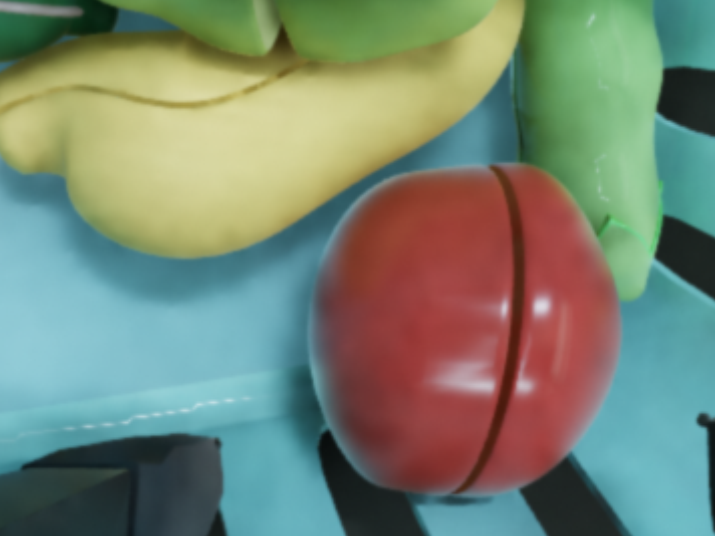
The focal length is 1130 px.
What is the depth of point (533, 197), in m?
0.178
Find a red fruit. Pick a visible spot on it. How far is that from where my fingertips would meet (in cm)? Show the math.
Where the fingertips would meet: pixel (459, 435), depth ≈ 15.6 cm
Red fruit: pixel (444, 312), depth ≈ 16.6 cm
Ahead = object depth − fingertip depth = 16.6 − 15.6 = 1.0 cm
Right of the fingertips ≈ -0.2 cm
Down from the fingertips ≈ -1.6 cm
Total distance = √(ahead² + right² + down²) = √(1.0² + (-0.2)² + (-1.6)²) = 1.9 cm
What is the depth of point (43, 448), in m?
0.199
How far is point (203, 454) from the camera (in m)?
0.145
